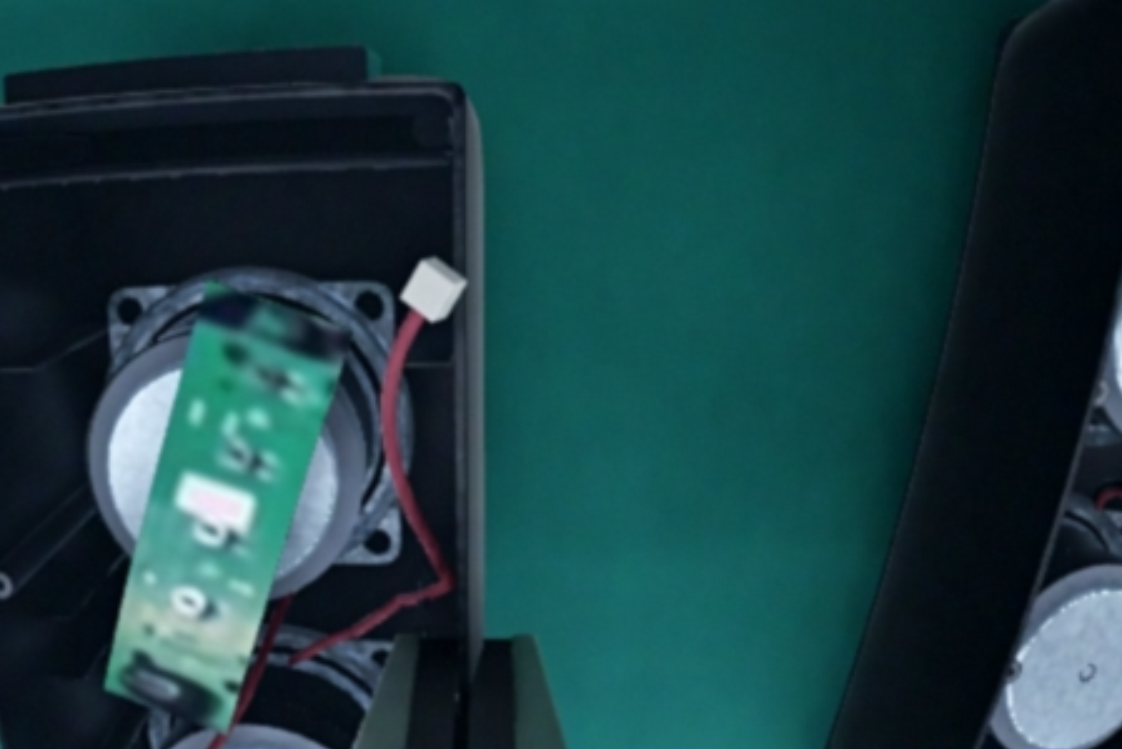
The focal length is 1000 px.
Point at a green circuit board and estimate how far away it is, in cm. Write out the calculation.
Pixel: (249, 434)
Edge pixels: (150, 485), (287, 528)
Apparent size = sqrt((287 - 150)^2 + (528 - 485)^2) = 144 px
True size ≈ 2.6 cm
Depth = focal length * true size / apparent size = 1000 * 2.6 / 144 = 18.1 cm
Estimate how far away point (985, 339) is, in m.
0.197
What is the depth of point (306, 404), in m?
0.165
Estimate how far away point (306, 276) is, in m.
0.204
